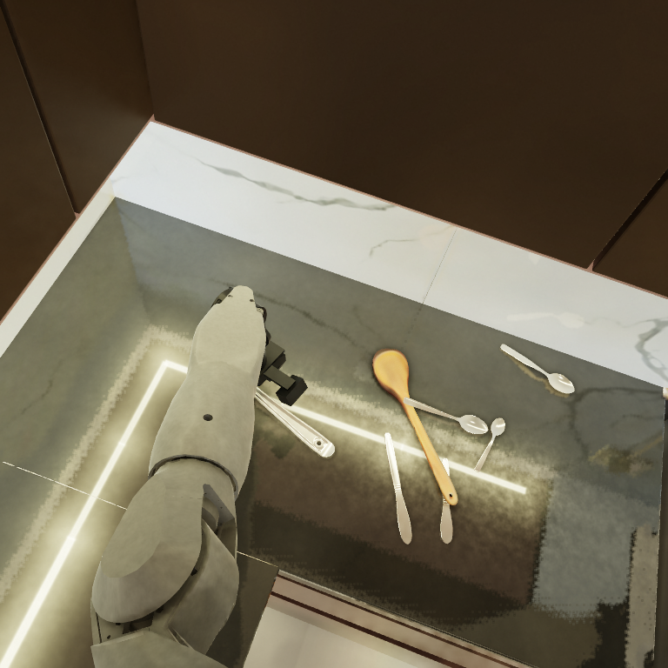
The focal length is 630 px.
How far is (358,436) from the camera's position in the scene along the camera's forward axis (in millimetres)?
1104

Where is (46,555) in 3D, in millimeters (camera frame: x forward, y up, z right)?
(951, -333, -433)

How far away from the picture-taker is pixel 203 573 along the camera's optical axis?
52.6cm

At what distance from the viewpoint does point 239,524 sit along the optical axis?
39.63 inches

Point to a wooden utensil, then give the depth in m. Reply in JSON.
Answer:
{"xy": [397, 370], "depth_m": 1.169}

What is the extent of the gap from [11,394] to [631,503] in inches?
42.62

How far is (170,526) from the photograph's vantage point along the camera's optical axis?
54.6 centimetres

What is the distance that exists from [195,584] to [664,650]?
88.8 cm

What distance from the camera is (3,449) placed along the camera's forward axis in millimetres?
1020

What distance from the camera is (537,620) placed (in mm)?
989

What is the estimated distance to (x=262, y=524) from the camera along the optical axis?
1.011 m

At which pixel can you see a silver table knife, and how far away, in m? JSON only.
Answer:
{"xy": [404, 524], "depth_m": 1.035}

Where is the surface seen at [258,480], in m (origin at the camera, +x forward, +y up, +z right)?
(1.045, -0.242, -0.124)

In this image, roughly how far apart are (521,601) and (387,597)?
0.215 metres

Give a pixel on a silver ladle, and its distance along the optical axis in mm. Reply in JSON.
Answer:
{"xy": [293, 423], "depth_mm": 1096}

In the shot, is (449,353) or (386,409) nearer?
(386,409)

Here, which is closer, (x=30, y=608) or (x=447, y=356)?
(x=30, y=608)

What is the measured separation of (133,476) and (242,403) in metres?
0.403

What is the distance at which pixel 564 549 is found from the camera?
1050 mm

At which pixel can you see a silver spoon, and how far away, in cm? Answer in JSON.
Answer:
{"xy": [475, 422], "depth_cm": 113.8}
